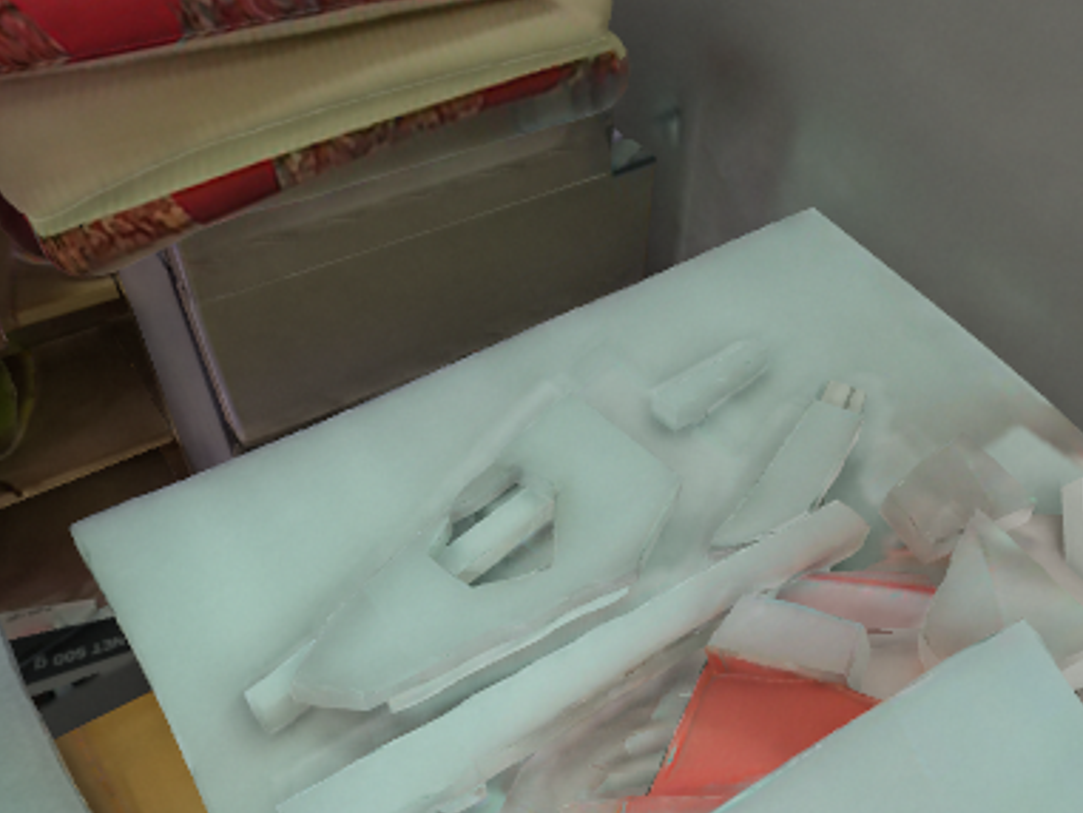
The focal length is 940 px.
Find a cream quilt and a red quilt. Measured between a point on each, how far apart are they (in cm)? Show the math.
Cream quilt: pixel (95, 120), depth: about 48.4 cm
Red quilt: pixel (277, 171), depth: about 54.6 cm
Gap in the image plane: about 7.2 cm
Depth gap = 54.6 - 48.4 = 6.2 cm
Total distance = sqrt(gap in the image plane^2 + depth gap^2) = sqrt(7.2^2 + 6.2^2) = 9.5 cm
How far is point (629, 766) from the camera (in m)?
0.393
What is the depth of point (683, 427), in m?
0.524
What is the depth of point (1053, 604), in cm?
36.6
